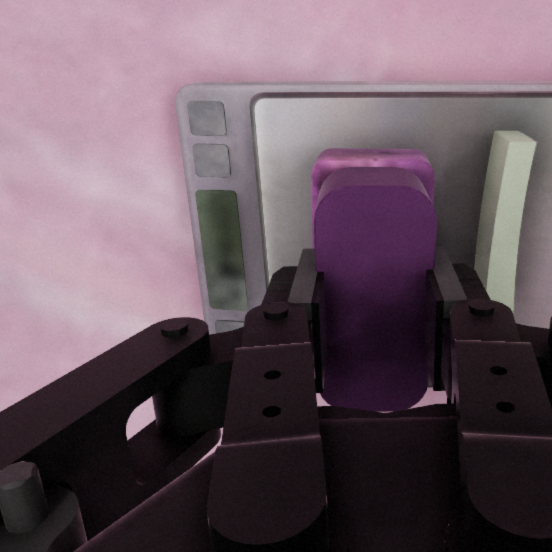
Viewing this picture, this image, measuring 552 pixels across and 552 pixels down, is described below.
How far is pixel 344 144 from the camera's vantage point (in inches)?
6.73

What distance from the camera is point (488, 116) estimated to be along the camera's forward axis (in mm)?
162

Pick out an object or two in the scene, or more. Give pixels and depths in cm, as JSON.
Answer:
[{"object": "curved light green block", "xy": [504, 184], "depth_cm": 15.0}]

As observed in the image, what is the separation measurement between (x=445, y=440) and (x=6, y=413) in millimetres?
64

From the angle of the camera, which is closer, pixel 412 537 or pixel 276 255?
pixel 412 537

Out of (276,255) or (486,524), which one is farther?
(276,255)

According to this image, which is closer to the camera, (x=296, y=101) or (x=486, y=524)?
(x=486, y=524)

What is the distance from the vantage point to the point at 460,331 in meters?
0.105

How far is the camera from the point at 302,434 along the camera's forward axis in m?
0.074

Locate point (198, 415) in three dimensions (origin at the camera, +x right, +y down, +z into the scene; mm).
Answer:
(-14, 26, 115)

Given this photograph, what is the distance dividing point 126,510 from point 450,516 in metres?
0.057

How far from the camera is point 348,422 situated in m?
0.085

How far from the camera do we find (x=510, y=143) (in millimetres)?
146

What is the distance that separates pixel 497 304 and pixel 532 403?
0.042 meters

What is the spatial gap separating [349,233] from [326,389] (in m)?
0.042

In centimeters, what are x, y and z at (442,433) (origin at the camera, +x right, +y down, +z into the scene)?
(2.3, 2.2, 8.0)

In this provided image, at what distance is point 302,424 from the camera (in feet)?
0.249

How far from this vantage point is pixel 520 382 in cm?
7.9
